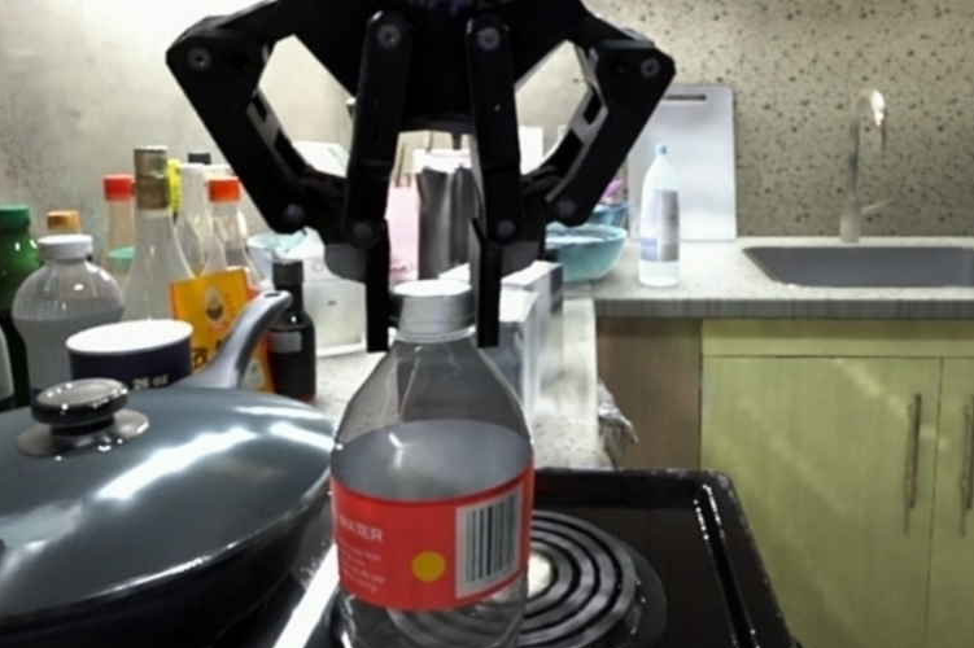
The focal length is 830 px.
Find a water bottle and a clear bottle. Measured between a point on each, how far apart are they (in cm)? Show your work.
Water bottle: pixel (660, 257), depth ≈ 145.2 cm
Clear bottle: pixel (432, 487), depth ≈ 24.0 cm
Gap in the image plane ≈ 21.8 cm
Depth gap = 145.2 − 24.0 = 121.2 cm
Straight-line distance = √(gap in the image plane² + depth gap²) = √(21.8² + 121.2²) = 123.1 cm
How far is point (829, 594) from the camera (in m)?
1.473
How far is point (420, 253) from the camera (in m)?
1.153
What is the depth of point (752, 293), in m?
1.408
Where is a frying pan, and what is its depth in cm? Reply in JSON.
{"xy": [158, 634], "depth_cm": 35.8}
